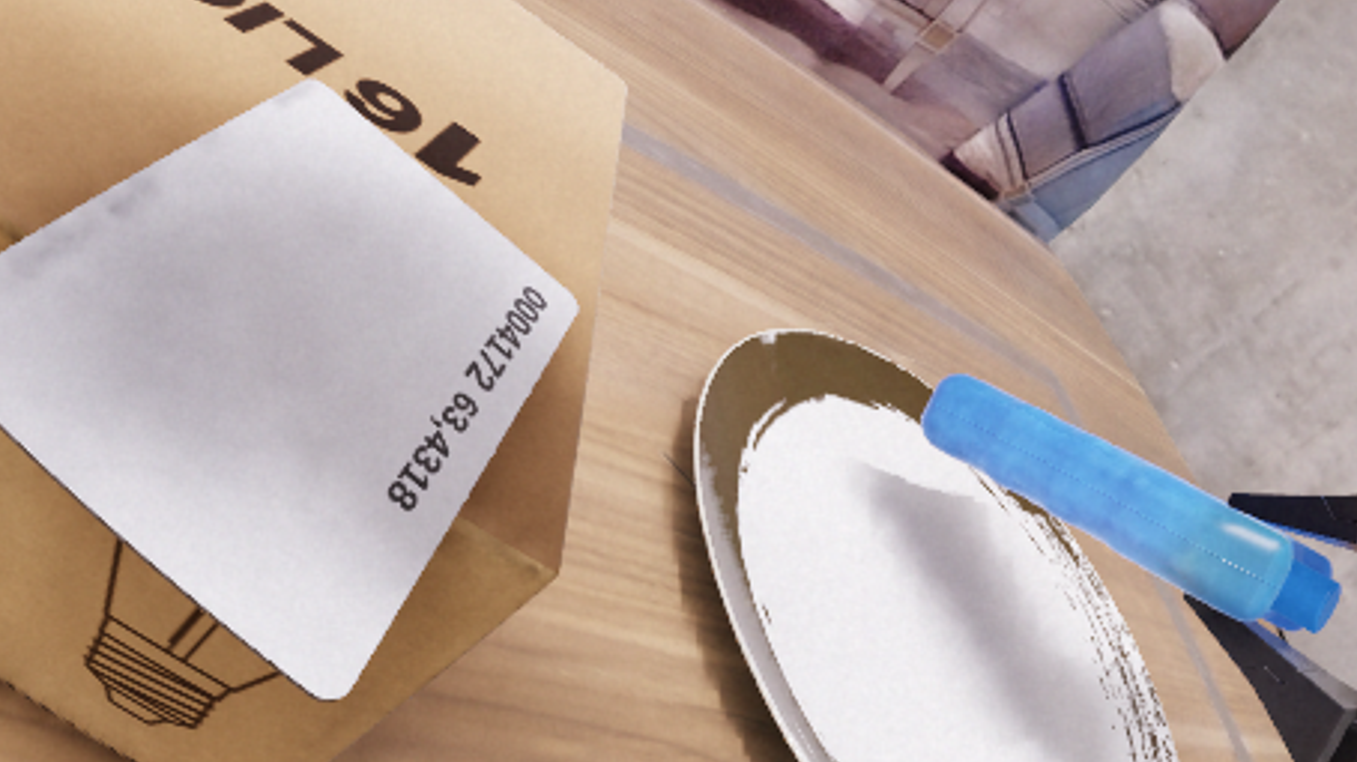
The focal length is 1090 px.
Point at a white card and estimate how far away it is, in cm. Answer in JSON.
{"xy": [342, 294], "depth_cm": 13.1}
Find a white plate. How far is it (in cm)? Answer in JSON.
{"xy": [1029, 667], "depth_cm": 35.6}
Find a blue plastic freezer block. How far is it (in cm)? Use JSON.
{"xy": [975, 422], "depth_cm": 31.6}
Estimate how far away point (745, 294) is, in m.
0.432
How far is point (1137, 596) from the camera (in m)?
0.486
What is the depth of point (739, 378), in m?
0.350
